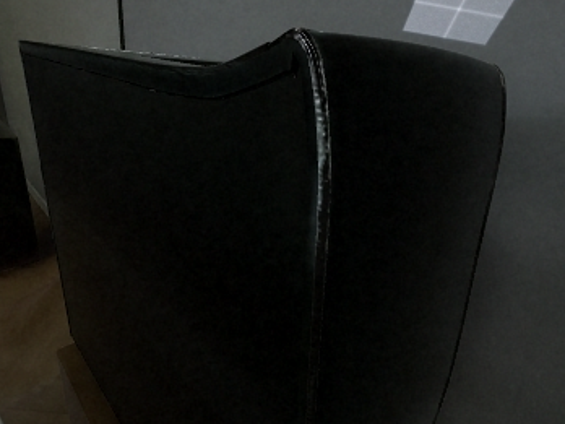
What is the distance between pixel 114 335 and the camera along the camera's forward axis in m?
0.346

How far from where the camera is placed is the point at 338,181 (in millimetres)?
119

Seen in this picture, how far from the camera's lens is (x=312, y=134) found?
11.4 cm

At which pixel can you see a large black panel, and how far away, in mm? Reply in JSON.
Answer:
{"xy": [302, 213], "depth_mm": 125}

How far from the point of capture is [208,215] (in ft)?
0.563

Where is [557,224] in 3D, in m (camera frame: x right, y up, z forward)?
(0.213, -0.010, 0.275)

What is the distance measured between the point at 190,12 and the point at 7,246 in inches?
45.84

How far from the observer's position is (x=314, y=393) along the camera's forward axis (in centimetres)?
14.0

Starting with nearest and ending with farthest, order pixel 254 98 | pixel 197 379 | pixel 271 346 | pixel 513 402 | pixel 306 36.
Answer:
pixel 306 36 → pixel 254 98 → pixel 271 346 → pixel 197 379 → pixel 513 402

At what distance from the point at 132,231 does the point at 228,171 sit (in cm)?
13.1

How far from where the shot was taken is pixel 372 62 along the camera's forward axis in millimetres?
124

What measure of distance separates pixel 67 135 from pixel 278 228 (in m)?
0.269

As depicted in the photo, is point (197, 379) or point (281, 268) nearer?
point (281, 268)

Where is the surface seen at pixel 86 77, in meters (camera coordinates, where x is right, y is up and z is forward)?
(-0.134, 0.093, 0.252)

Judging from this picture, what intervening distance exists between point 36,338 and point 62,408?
28.0 centimetres

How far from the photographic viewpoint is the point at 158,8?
0.629 metres

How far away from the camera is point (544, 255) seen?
285 mm

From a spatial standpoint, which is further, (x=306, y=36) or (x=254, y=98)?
(x=254, y=98)
